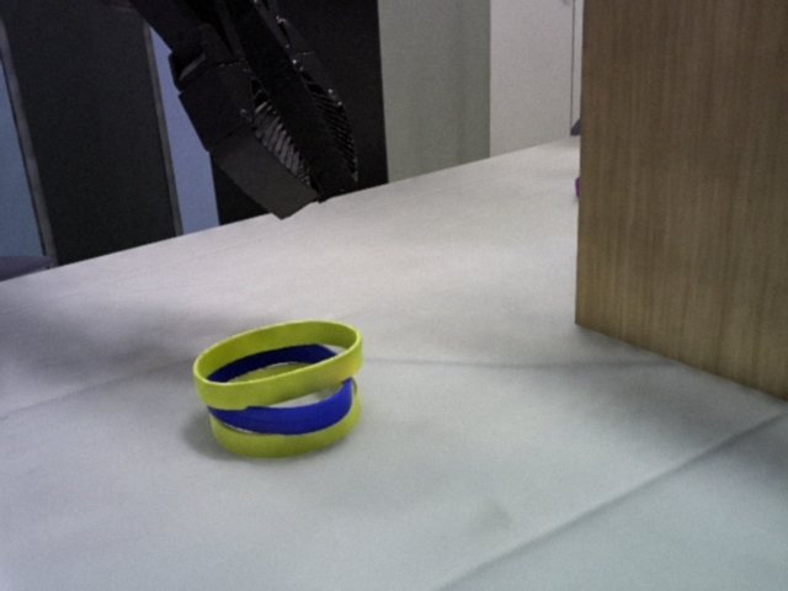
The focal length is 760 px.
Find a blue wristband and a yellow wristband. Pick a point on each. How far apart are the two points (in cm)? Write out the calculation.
Blue wristband: at (254, 416), depth ≈ 30.5 cm
Yellow wristband: at (209, 392), depth ≈ 30.9 cm
Difference across the image ≈ 2.1 cm
Depth difference = 30.9 - 30.5 = 0.4 cm
Distance = √(difference across the image² + depth difference²) = √(2.1² + 0.4²) = 2.1 cm
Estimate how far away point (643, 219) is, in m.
0.365
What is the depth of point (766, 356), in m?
0.330
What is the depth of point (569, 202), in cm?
68.2
